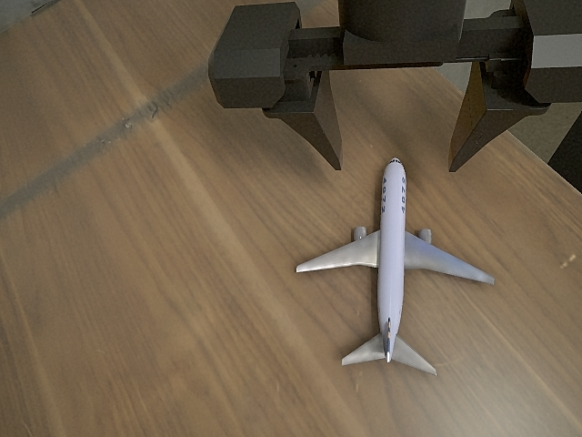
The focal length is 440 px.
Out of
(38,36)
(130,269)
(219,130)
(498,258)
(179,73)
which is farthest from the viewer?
(38,36)

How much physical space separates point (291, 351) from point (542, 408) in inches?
6.09

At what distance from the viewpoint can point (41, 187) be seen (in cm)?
40.1

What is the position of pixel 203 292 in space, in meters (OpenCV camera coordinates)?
(-0.066, 0.055, 0.330)

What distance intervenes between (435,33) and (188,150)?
24.9cm

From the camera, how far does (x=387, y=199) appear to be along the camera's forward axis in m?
0.30

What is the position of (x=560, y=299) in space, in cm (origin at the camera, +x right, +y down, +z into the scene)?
(17.1, 5.1, 28.0)

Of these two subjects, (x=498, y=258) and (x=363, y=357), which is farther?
(x=498, y=258)

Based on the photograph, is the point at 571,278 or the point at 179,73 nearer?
the point at 571,278

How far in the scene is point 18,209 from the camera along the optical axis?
0.40m

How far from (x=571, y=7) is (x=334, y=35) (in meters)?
0.10

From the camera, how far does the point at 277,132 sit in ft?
1.22

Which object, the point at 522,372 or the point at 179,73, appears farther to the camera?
the point at 179,73

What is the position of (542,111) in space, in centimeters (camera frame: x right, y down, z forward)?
(11.5, -4.9, 20.2)

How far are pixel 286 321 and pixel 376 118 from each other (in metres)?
0.18

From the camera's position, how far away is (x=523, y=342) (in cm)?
27.5

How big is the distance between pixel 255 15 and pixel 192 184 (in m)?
0.17

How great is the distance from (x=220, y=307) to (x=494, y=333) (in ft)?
0.61

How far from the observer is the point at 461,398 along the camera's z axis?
27.0 centimetres

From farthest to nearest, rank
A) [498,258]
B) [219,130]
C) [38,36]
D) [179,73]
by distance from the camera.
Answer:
[38,36]
[179,73]
[219,130]
[498,258]

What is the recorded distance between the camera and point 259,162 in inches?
14.35

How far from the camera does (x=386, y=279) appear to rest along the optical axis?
28.3 centimetres

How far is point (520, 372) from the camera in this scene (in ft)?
0.88
